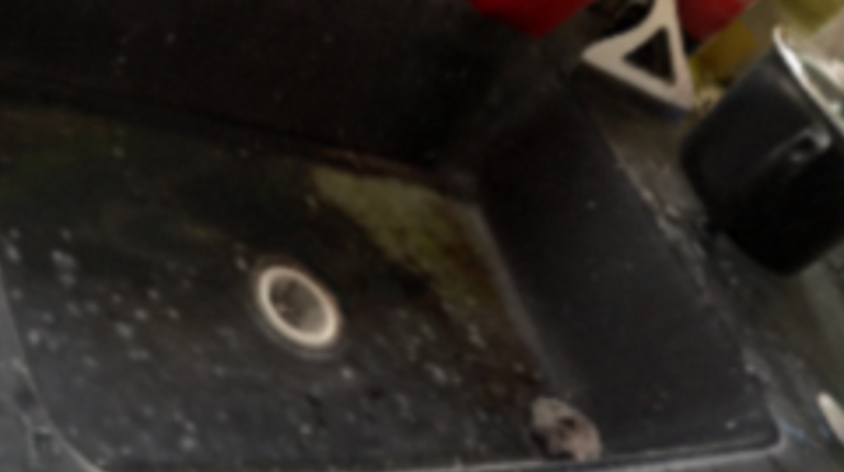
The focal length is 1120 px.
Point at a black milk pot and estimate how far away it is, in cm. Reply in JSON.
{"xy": [807, 183], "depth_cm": 78.3}
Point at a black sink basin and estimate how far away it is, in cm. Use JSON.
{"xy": [400, 64], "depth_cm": 75.4}
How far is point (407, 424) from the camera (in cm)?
60.7
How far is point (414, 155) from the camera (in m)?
0.804
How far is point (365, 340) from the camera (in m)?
0.638
